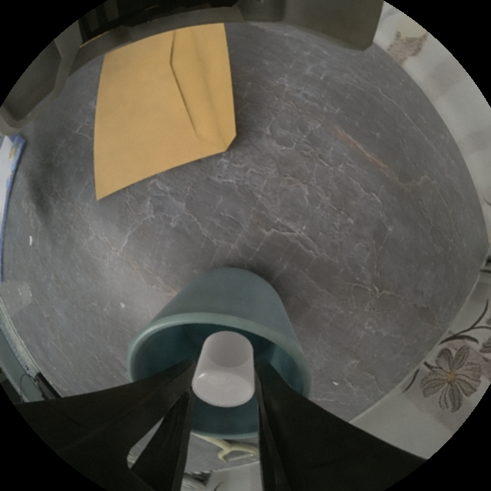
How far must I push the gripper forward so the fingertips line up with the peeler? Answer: about 5.3 centimetres
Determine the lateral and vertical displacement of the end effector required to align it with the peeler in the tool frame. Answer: left 1.7 centimetres; down 20.1 centimetres
